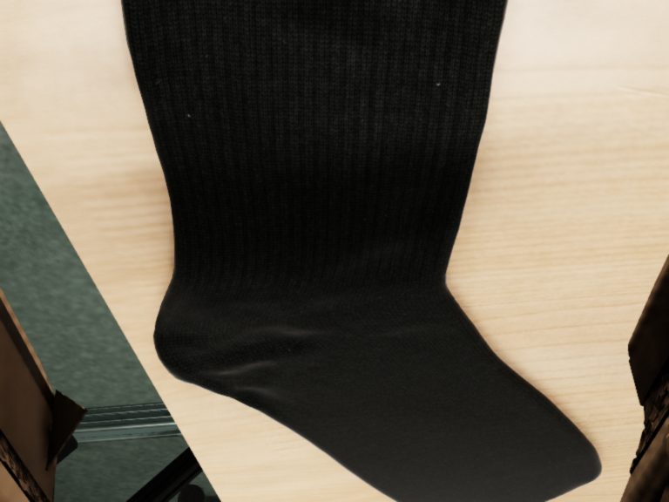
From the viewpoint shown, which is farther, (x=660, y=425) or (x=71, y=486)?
(x=71, y=486)

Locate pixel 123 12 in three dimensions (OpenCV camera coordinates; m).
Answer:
(-0.041, -0.046, 0.143)

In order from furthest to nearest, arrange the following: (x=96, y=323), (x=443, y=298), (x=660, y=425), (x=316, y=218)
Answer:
(x=96, y=323) > (x=443, y=298) > (x=316, y=218) > (x=660, y=425)

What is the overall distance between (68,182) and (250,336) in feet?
0.231

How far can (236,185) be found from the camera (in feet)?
0.569

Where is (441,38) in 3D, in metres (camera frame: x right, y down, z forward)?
(0.021, -0.042, 0.146)

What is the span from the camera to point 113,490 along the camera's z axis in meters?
1.692

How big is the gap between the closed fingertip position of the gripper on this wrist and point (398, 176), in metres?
0.040

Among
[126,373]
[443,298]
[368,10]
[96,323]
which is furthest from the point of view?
[126,373]

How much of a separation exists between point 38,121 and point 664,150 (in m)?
0.145

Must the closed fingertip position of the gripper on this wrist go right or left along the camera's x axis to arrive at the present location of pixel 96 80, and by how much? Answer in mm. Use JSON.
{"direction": "left", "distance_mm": 52}

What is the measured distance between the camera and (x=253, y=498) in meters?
0.308

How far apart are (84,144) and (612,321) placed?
15.9 cm

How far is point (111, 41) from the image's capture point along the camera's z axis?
0.150 m

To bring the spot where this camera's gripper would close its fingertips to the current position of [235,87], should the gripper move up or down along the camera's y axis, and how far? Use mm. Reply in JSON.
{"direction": "up", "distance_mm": 24}

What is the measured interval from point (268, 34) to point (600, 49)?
69 mm

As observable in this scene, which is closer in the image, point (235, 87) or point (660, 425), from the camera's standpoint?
point (660, 425)

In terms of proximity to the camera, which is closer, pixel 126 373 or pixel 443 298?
pixel 443 298

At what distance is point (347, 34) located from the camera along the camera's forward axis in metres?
0.147

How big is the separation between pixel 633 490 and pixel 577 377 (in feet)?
0.514

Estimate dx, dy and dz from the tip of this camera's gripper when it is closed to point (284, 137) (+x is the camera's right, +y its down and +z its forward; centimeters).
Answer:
(-1.2, -1.5, 3.0)

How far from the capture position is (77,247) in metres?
0.194

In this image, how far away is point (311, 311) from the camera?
20.6 cm

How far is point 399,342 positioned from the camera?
0.720 feet

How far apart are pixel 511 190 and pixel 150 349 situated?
0.396 feet

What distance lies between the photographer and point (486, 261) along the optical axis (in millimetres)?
202

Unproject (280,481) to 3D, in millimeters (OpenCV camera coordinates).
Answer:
(-22, 93, 297)
